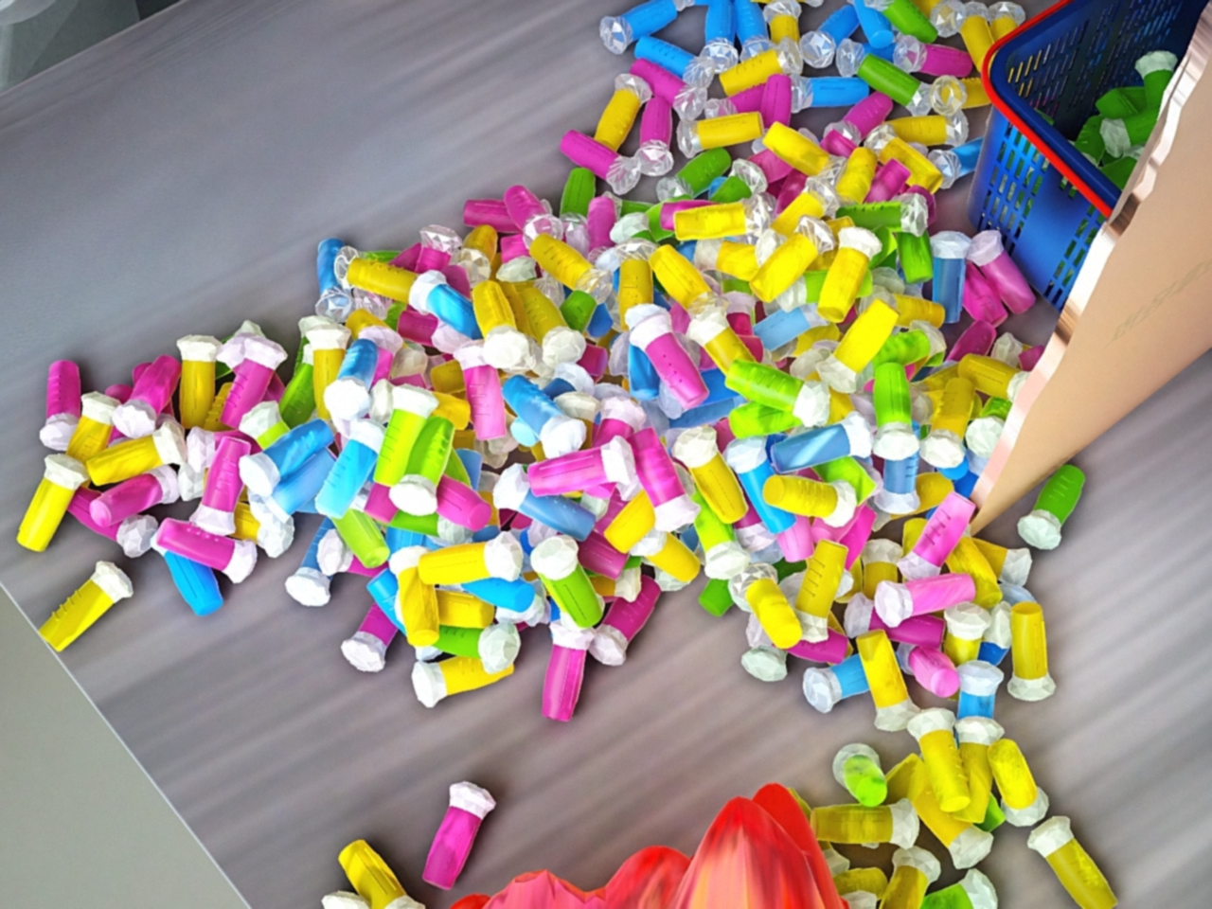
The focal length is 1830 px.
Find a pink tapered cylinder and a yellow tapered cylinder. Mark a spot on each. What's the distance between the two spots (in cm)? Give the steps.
Pink tapered cylinder: pixel (606, 162), depth ≈ 117.7 cm
Yellow tapered cylinder: pixel (381, 881), depth ≈ 95.5 cm
Gap in the image plane ≈ 42.8 cm
Depth gap = 117.7 - 95.5 = 22.2 cm
Distance = √(gap in the image plane² + depth gap²) = √(42.8² + 22.2²) = 48.2 cm
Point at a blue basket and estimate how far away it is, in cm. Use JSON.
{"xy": [1042, 239], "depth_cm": 112.6}
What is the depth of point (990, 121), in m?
1.11
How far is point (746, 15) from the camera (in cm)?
124.2
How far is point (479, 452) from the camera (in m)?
1.06
